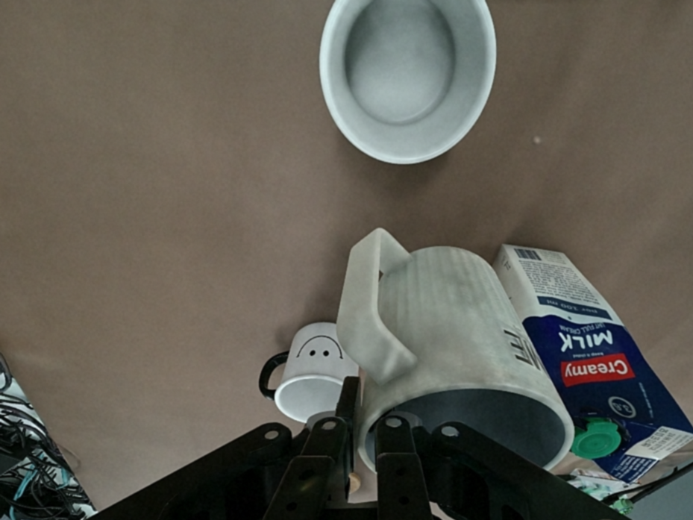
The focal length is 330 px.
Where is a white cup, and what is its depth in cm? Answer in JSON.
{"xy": [374, 54], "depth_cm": 24.3}
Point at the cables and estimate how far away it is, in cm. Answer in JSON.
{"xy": [22, 485], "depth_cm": 66.2}
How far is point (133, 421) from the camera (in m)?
0.55
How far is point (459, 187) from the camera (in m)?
0.31
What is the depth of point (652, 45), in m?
0.24
